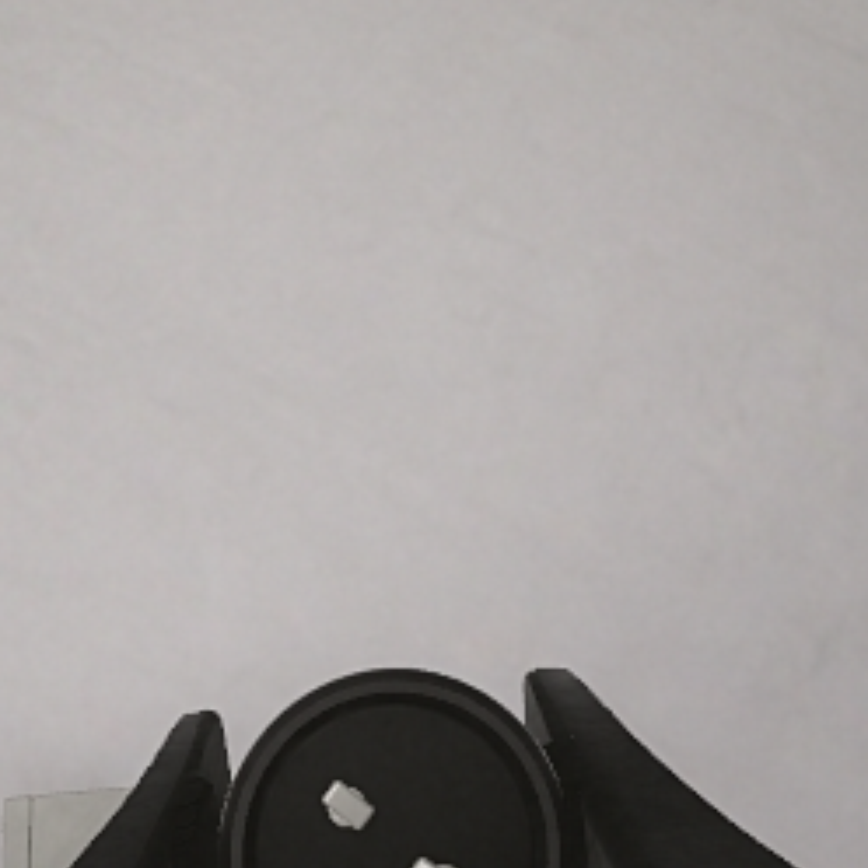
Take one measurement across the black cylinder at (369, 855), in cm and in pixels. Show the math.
Actual span ≈ 2.8 cm
Edges: (217, 855), (573, 855)
Span in pixels = 573 − 217 = 356 px
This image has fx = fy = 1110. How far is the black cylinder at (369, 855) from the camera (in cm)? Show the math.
Depth = focal length × actual span ÷ span in pixels = 1110 × 2.8 ÷ 356 = 8.7 cm
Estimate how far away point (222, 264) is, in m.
0.241
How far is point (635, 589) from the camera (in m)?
0.223
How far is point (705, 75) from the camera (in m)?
0.272
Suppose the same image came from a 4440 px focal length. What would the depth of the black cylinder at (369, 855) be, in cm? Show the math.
Depth = focal length × actual span ÷ span in pixels = 4440 × 2.8 ÷ 356 = 34.9 cm
